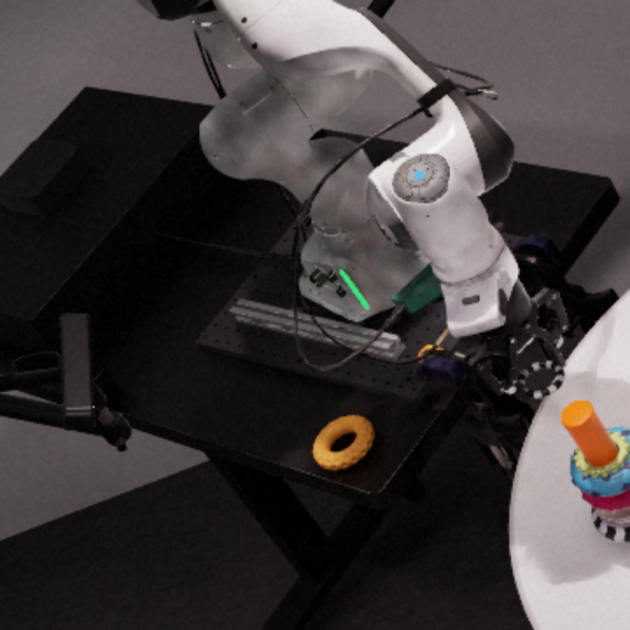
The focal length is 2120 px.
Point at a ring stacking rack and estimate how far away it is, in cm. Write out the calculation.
Position in the image: (594, 434)
Edge pixels: (570, 402), (607, 465)
Apparent size = sqrt((607 - 570)^2 + (465 - 402)^2) = 73 px
Real size ≈ 8.8 cm
Depth = focal length * real size / apparent size = 2120 * 8.8 / 73 = 255.6 cm
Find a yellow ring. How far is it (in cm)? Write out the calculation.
Position in the image: (350, 454)
Edge pixels: (315, 457), (372, 428)
Apparent size = sqrt((372 - 315)^2 + (457 - 428)^2) = 64 px
Real size ≈ 8.6 cm
Depth = focal length * real size / apparent size = 2120 * 8.6 / 64 = 284.9 cm
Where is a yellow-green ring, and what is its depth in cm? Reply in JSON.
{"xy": [588, 469], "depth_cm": 246.3}
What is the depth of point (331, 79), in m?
2.761
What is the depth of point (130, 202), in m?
3.341
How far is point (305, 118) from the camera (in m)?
2.766
